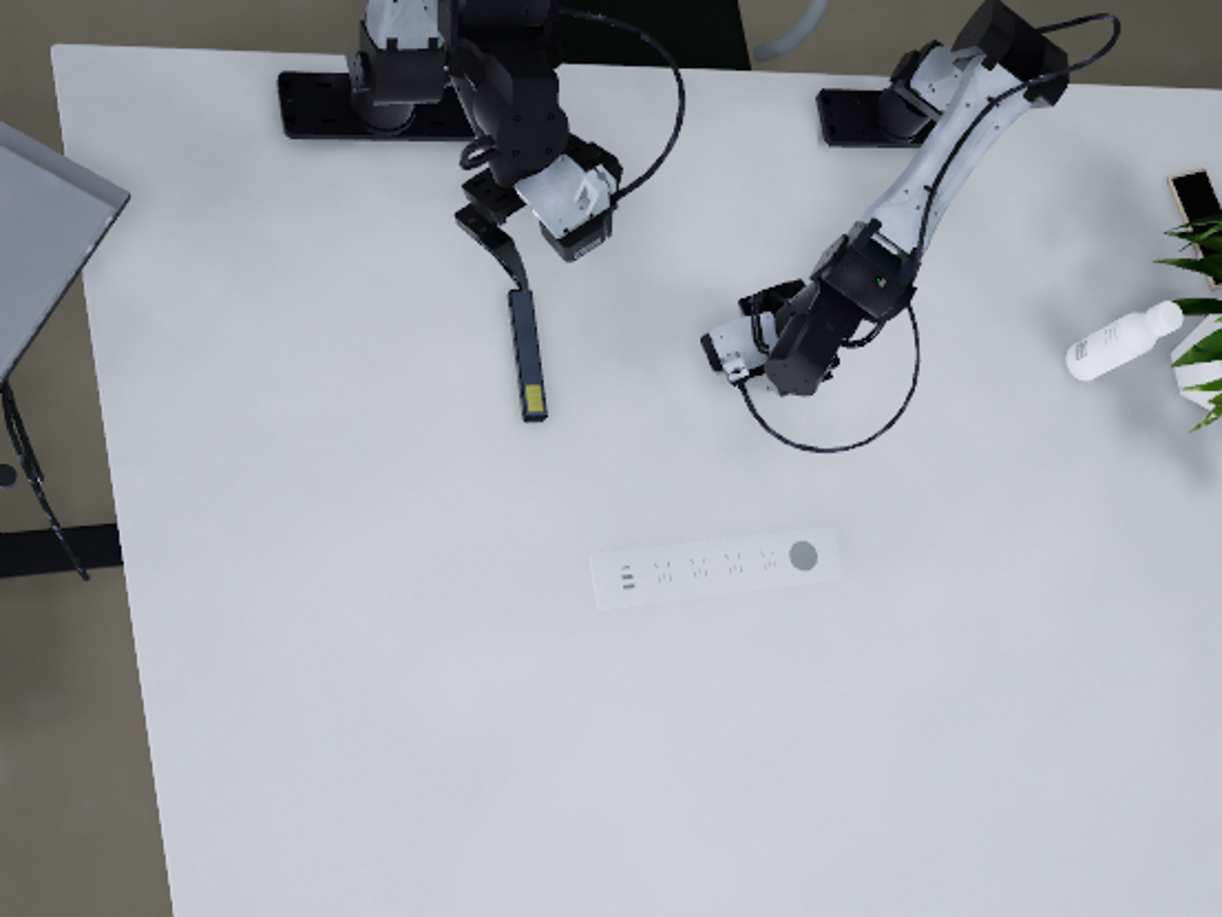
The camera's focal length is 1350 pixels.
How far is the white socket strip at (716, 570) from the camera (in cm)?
147.5
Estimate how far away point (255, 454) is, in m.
1.28
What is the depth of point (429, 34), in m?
1.25
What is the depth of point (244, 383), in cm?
129.5
